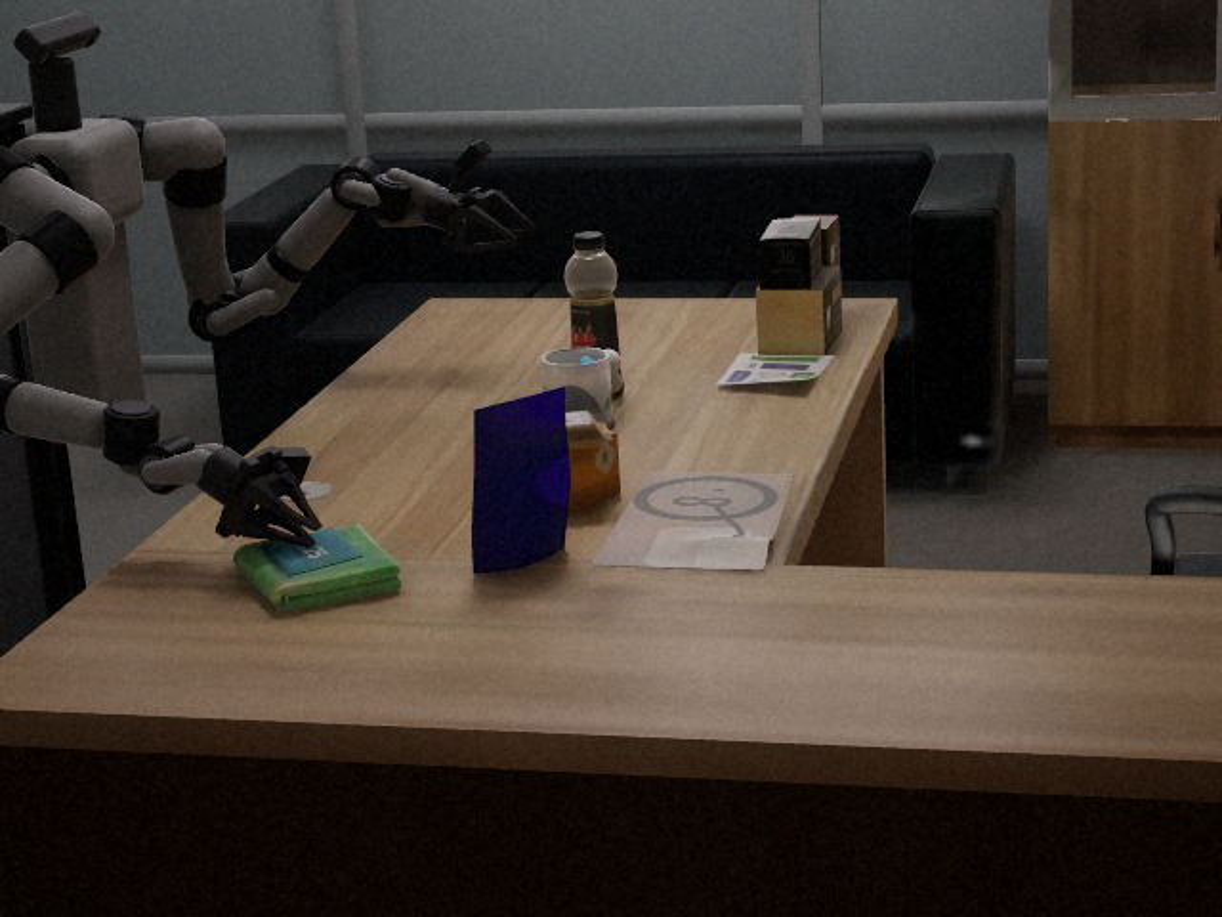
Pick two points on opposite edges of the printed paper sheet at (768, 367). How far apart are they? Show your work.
Real size ~ 14.3 cm
Opposite edges: (727, 370), (828, 363)
Size in pixels = sqrt((828 - 727)**2 + (370 - 363)**2) = 101 px
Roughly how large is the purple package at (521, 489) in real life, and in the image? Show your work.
Real size ~ 19.6 cm
Opposite edges: (521, 397), (521, 567)
Size in pixels = 567 - 397 = 170 px
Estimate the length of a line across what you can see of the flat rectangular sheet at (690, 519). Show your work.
Real size ~ 18.8 cm
Opposite edges: (618, 518), (778, 522)
Size in pixels = sqrt((778 - 618)**2 + (522 - 518)**2) = 160 px
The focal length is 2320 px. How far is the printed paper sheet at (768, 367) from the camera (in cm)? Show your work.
Depth = focal length * real size / size in pixels = 2320 * 14.3 / 101 = 328.5 cm
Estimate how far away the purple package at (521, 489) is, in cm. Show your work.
Depth = focal length * real size / size in pixels = 2320 * 19.6 / 170 = 267.5 cm
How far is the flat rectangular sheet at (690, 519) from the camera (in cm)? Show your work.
Depth = focal length * real size / size in pixels = 2320 * 18.8 / 160 = 272.6 cm
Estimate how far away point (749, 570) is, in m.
2.52
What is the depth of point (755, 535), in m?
2.61
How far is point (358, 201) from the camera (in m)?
3.26
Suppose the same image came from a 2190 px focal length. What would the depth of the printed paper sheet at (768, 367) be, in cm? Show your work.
Depth = focal length * real size / size in pixels = 2190 * 14.3 / 101 = 310.1 cm
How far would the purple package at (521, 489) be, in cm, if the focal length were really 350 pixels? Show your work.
Depth = focal length * real size / size in pixels = 350 * 19.6 / 170 = 40.4 cm
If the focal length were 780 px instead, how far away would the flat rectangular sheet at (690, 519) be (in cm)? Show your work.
Depth = focal length * real size / size in pixels = 780 * 18.8 / 160 = 91.7 cm
